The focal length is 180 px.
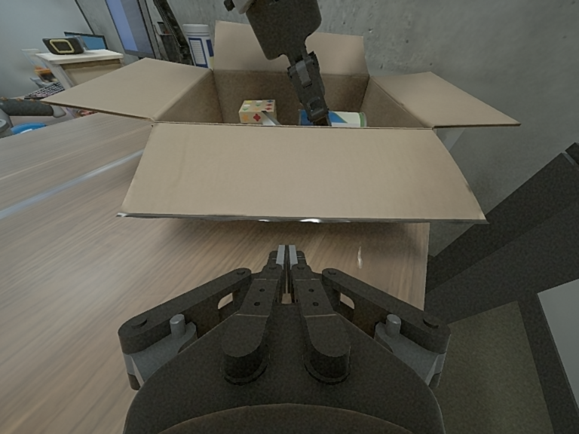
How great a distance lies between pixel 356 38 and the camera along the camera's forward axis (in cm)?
34.8

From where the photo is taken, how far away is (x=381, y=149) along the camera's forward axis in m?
0.17

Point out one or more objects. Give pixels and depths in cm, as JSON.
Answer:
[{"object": "brown cardboard box", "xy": [260, 184], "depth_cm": 15.3}, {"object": "small black box", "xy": [60, 47], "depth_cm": 44.9}]

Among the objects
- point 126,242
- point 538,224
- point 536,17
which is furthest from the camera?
point 536,17

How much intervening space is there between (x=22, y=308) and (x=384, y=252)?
0.34m

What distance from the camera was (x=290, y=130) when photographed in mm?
179

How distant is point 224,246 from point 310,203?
11.4cm

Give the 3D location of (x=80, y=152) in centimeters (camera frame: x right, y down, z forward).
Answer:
(-37.2, -11.5, 32.5)

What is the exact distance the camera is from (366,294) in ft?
0.29

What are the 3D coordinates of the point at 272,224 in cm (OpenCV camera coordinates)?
(-2.1, 0.9, 22.6)

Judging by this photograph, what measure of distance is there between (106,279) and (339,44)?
1.637ft

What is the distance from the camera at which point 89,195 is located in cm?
25.1

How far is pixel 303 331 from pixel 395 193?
0.430ft

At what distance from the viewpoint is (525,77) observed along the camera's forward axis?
0.60 metres

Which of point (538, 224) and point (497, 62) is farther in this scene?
point (497, 62)

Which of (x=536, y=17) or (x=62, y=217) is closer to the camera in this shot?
(x=62, y=217)

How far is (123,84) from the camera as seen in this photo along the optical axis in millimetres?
219

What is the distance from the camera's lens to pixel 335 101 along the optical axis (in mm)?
352
